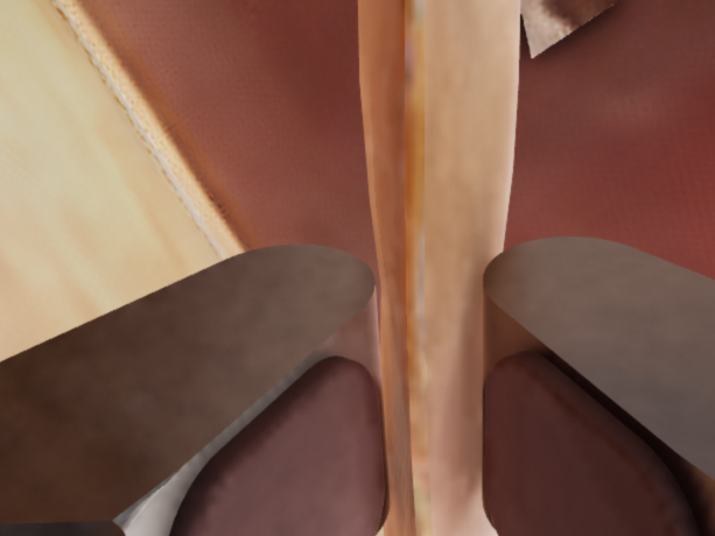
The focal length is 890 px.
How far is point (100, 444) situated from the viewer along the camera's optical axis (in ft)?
0.258

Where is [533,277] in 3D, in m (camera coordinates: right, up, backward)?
(0.020, -0.001, -0.098)

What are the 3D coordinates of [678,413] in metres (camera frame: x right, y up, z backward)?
(0.028, -0.013, -0.076)

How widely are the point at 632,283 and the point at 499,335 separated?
0.016 meters

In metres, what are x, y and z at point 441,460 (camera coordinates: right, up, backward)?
(0.009, -0.021, -0.097)

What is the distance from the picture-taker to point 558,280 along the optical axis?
0.097 m

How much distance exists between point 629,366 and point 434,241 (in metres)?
0.022

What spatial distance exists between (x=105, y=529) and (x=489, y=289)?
46 millimetres

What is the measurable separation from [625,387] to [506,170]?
0.044 meters

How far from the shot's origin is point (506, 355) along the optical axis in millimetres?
91

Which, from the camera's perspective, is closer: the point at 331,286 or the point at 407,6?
the point at 407,6

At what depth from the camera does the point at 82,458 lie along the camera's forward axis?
0.077 metres

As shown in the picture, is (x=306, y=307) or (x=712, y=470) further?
(x=306, y=307)

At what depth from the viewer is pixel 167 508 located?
2.94 inches

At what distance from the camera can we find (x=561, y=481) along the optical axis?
0.086 meters

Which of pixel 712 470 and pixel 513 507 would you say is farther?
pixel 513 507

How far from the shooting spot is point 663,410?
77 mm

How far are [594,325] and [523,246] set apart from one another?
0.060 ft

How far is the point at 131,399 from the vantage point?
8.4cm

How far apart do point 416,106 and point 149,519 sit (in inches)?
1.61

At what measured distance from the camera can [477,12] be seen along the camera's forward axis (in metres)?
0.092
